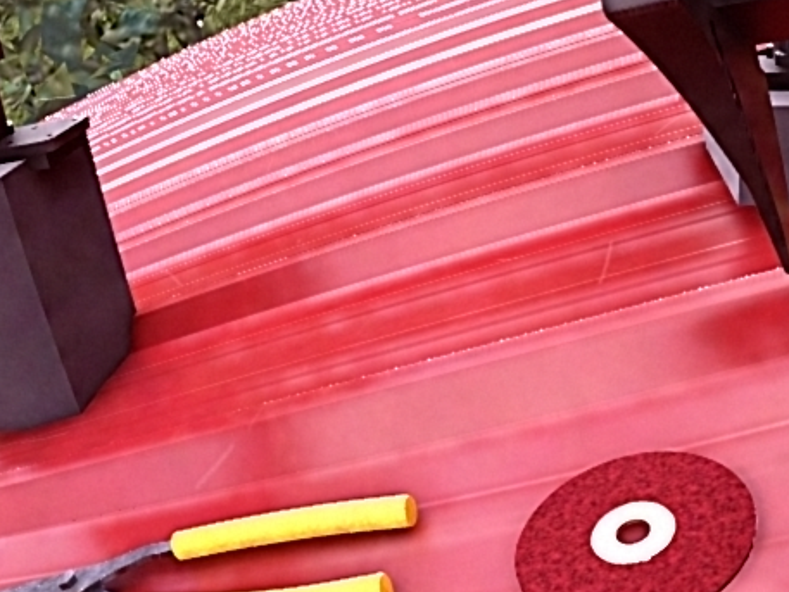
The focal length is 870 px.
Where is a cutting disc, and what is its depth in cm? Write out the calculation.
Pixel: (572, 522)
Opposite edges: (518, 581), (754, 503)
Apparent span = sqrt((754 - 518)^2 + (581 - 503)^2) = 249 px
Physical span: about 10.3 cm
Distance from the camera = focal length * physical span / apparent span = 870 * 10.3 / 249 = 36.0 cm
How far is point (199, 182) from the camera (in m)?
1.287
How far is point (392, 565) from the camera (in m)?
0.397
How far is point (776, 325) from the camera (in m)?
0.413
